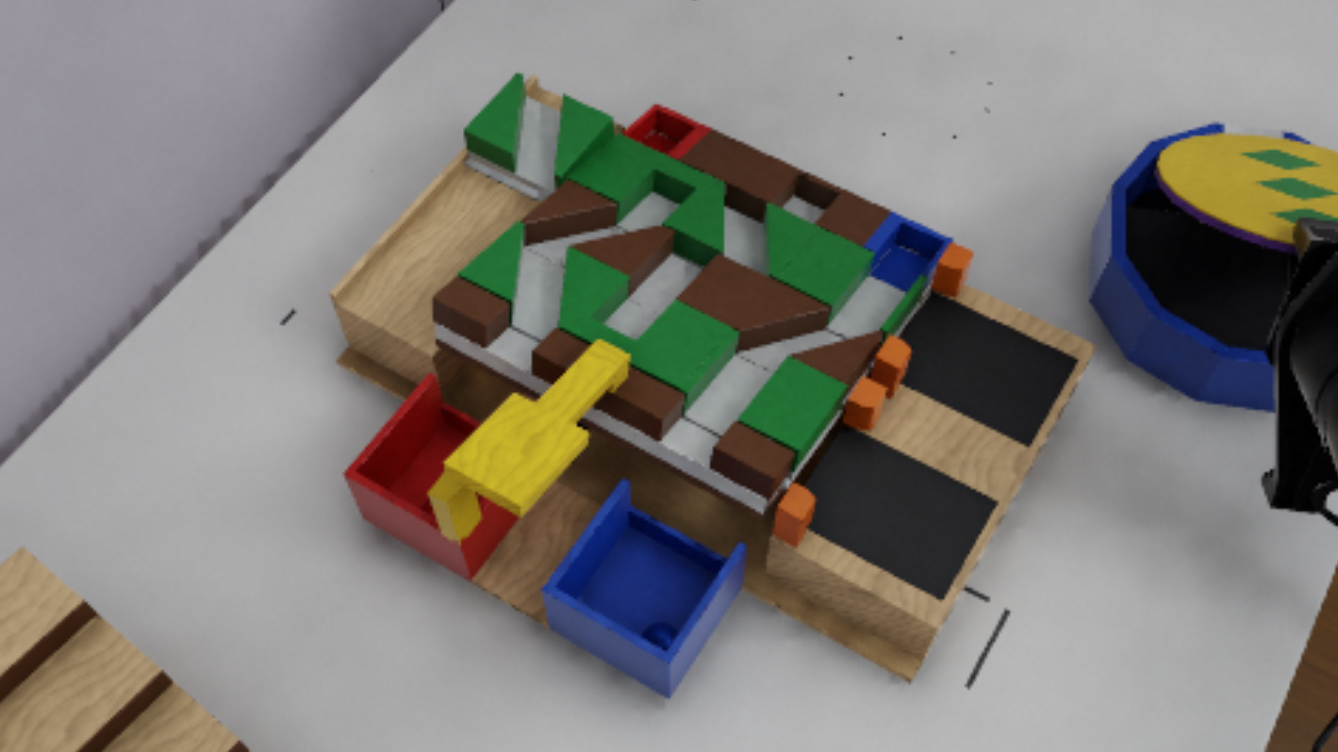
Ignore everything else; how wide is the slant tile @ <521, 125>?
Answer: Roughly 5.9 cm.
How far off is the maze @ <569, 501> from whoever took this picture?
Answer: Roughly 60.0 cm.
Checking: how far is the maze @ <569, 501> from the slant tile @ <521, 125>?
Answer: Roughly 19.9 cm.
Need the closer of the green block @ <790, 414> and the slant tile @ <521, 125> to the camera.
Answer: The green block.
